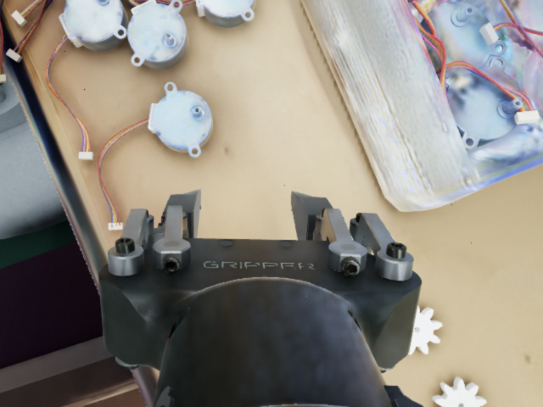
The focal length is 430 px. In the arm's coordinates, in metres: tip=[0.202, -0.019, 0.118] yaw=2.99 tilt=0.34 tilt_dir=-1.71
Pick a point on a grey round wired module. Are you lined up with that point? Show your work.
Grey round wired module: at (181, 120)
Spot straight below the gripper: (242, 196)
Offset right in the picture ≈ -0.039 m
Offset up in the picture ≈ 0.047 m
Picture right, in the arm's axes = (cos(yaw), sin(yaw)) = (cos(2.99), sin(2.99)) = (-0.989, 0.151)
Picture up, in the arm's axes = (-sin(yaw), cos(yaw)) = (-0.151, -0.989)
Move = offset right × picture right + offset up × picture up = -0.039 × (-0.989, 0.151) + 0.047 × (-0.151, -0.989) = (0.031, -0.052) m
New position = tip + move = (0.202, -0.019) + (0.031, -0.052) = (0.233, -0.071) m
Distance to move = √(0.031² + (-0.052)²) = 0.061 m
Lined up (within 0.02 m)? 0.061 ≥ 0.02, so no
